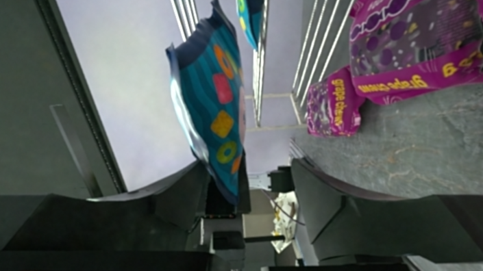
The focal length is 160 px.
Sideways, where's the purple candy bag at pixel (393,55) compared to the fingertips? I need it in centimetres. I'd say 16.8 centimetres right.
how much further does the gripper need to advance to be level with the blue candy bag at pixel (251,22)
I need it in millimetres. Something like 284 millimetres.
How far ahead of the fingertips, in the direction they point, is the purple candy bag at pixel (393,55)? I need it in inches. Around 4.4 inches forward.
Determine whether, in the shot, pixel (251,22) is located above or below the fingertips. In the shot, pixel (251,22) is above the fingertips.
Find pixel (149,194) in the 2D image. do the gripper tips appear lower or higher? In the 2D image, the gripper tips appear higher than pixel (149,194).
